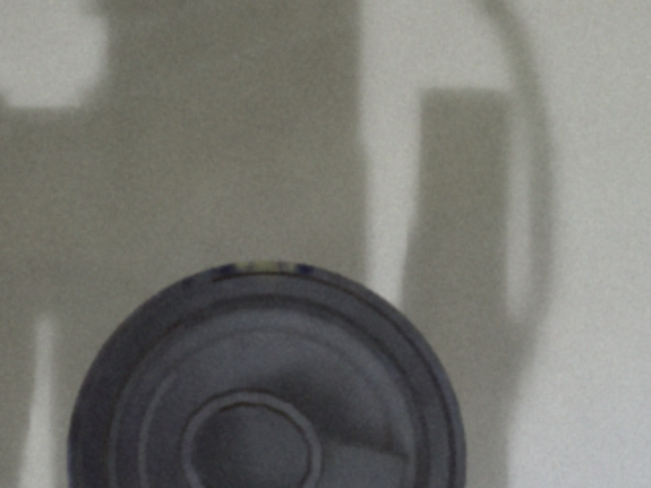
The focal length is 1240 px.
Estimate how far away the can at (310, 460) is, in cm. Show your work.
Real size ≈ 5.4 cm
Opposite edges: (66, 460), (466, 460)
Apparent size = 466 − 66 = 400 px
Depth = focal length × real size / apparent size = 1240 × 5.4 / 400 = 16.7 cm
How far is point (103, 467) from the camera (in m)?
0.169
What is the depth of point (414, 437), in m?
0.169
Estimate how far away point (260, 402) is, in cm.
16.7
